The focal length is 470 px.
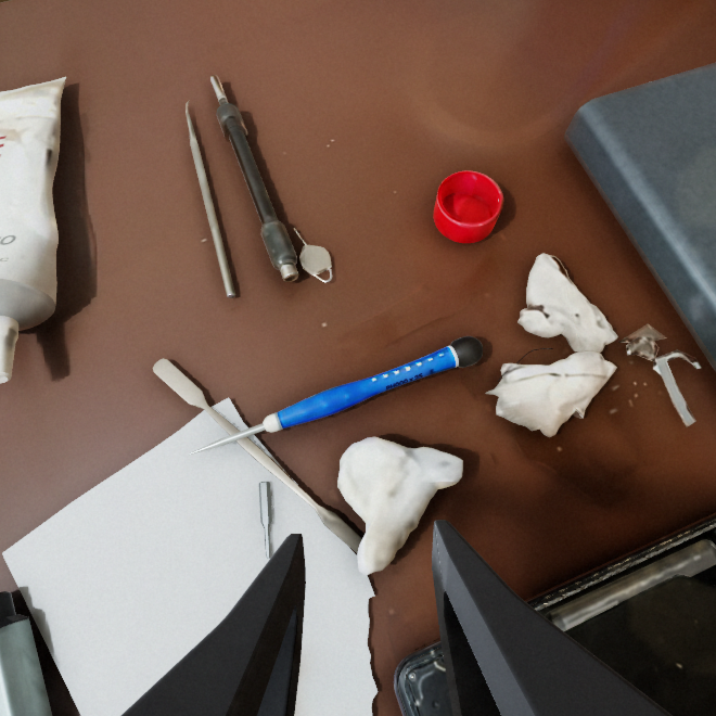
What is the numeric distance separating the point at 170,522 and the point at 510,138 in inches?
9.77

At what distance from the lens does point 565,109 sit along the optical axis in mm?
258

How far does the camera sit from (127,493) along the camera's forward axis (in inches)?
7.36

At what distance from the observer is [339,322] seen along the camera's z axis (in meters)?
0.214

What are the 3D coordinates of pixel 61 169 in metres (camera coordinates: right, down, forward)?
(-0.150, -0.095, 0.243)

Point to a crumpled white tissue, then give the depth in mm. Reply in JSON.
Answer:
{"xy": [392, 475], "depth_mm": 171}

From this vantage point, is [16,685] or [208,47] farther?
[208,47]

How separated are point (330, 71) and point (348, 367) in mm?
176

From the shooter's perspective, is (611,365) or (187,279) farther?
(187,279)

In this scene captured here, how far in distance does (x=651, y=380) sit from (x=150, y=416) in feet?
0.720

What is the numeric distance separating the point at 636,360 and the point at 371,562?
148mm

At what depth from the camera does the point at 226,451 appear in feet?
0.631

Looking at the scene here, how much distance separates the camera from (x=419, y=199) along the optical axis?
23.7 centimetres

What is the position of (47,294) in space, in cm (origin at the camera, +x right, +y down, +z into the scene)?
(-12.7, -2.6, 19.6)

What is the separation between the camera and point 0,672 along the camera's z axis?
15.4cm

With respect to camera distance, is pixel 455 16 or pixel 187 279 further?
pixel 455 16

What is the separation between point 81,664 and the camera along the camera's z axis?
167 mm

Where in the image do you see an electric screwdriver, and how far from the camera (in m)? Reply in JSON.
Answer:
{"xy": [22, 699], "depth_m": 0.153}

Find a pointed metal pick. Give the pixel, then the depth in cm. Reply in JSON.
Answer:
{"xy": [217, 237], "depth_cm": 22.4}

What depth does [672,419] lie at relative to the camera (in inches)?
7.82
